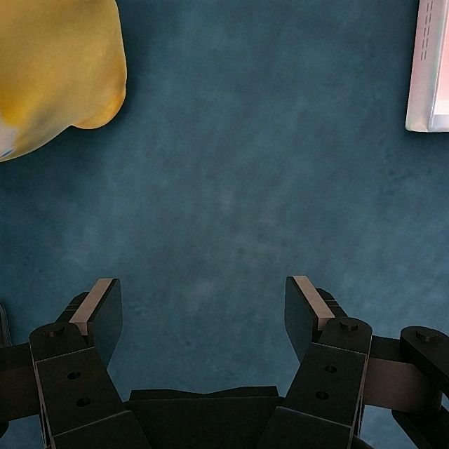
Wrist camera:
[request] What two moves in the plane normal to the approach direction would put the TCP in line with pixel (x=382, y=118)?
[reply] right: 9 centimeters / up: 7 centimeters
[request] Say how far the tool tip is from pixel (x=261, y=349).
[reply] 10 centimeters
[request] Along the direction of approach, how far does pixel (x=382, y=118) lie ahead of the tips?
[reply] 7 centimeters
[request] Can you confirm the jaws are lined up with pixel (x=31, y=309) to within 5.1 centimeters? True or false?
[reply] false
[request] How far ahead of the fingertips is pixel (x=31, y=309), measured along the gripper's pointing direction?
[reply] 7 centimeters
